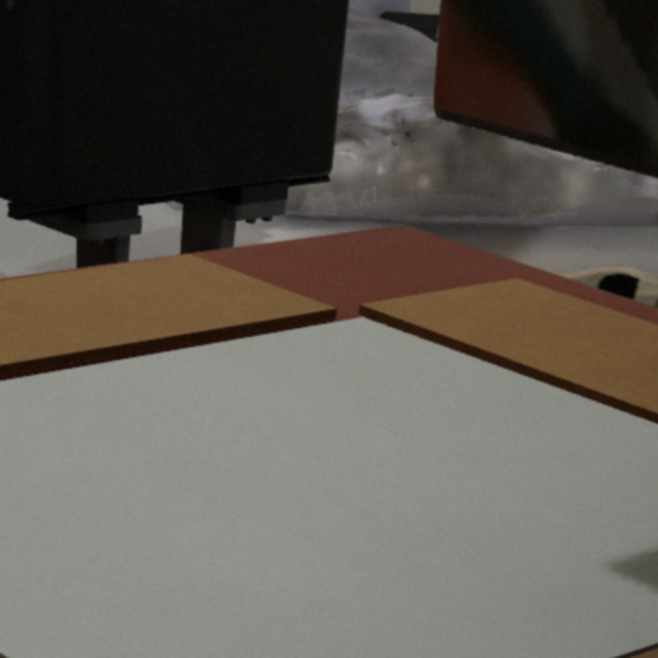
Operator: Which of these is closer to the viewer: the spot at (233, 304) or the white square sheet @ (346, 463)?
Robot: the white square sheet @ (346, 463)
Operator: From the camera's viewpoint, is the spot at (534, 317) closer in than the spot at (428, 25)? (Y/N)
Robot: Y
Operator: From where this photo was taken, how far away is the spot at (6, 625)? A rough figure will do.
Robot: 45cm
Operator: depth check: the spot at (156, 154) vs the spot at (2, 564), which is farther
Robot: the spot at (156, 154)
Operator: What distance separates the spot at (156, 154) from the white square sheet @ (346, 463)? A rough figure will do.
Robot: 34cm
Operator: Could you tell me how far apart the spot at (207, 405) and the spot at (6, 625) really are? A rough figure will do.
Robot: 14cm
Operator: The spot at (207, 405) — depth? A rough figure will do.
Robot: 59cm
